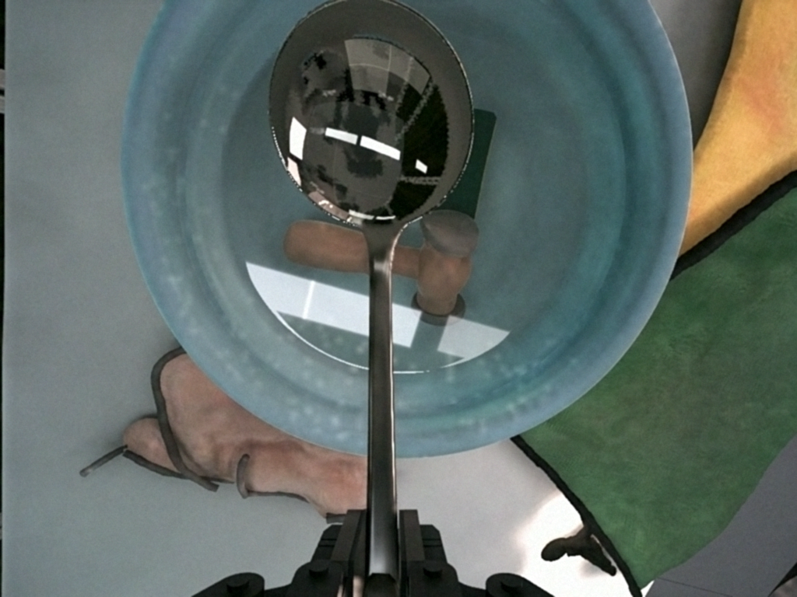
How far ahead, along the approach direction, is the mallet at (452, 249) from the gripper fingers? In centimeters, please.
About 6.6 cm along the axis.
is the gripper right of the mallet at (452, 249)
no
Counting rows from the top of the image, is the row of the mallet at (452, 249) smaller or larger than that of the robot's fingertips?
The row number is smaller for the mallet at (452, 249).
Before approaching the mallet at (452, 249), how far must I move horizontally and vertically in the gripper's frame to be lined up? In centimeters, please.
It's 3.6 cm to the right and 12.3 cm up.
